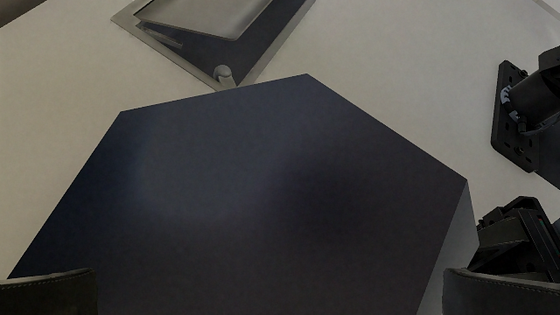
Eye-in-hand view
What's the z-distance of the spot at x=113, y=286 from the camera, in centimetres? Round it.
Approximately 16 cm.
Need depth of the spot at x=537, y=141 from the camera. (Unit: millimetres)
Approximately 544 mm.
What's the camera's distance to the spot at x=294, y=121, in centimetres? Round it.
Approximately 20 cm.
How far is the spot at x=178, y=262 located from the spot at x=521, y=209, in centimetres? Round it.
Approximately 25 cm.
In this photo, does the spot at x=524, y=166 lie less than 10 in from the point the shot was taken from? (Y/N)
N.
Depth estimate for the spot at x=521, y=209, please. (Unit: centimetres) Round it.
Approximately 29 cm.
